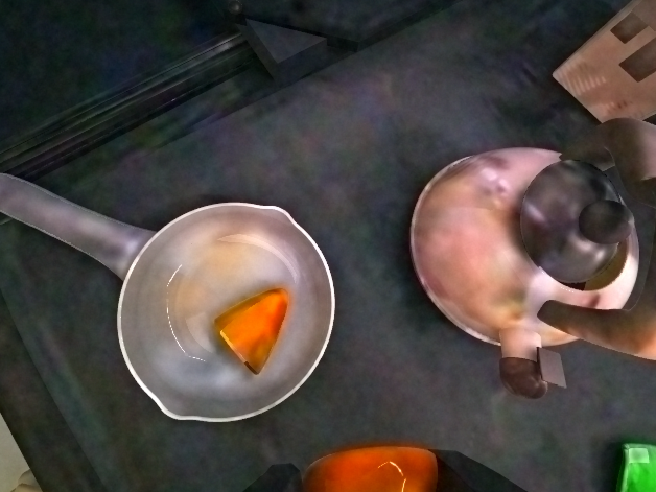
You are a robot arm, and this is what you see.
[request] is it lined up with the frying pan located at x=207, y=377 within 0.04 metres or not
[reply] no
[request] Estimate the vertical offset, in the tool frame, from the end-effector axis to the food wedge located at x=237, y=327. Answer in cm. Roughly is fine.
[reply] up by 3 centimetres
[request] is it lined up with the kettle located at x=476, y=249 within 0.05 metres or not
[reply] no
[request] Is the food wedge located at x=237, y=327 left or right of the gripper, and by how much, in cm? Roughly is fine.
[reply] left by 6 centimetres
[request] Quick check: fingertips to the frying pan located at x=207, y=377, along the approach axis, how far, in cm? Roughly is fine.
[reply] around 9 centimetres
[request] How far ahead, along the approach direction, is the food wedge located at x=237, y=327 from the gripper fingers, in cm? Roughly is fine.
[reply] around 6 centimetres
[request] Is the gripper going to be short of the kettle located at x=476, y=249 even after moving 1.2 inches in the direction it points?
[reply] yes
